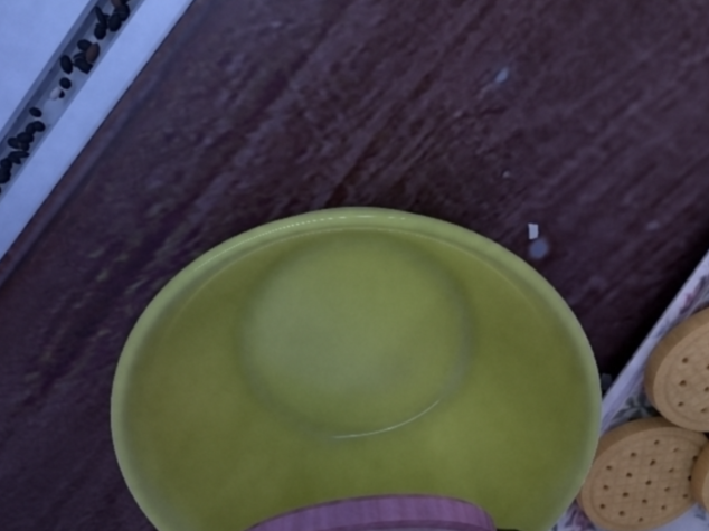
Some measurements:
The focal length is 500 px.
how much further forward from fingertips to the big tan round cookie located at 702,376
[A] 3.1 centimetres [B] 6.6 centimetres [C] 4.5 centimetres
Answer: B
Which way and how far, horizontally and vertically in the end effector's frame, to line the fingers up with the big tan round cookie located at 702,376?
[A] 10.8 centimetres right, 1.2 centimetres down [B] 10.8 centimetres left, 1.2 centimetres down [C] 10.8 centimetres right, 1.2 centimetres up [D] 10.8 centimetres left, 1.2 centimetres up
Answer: A
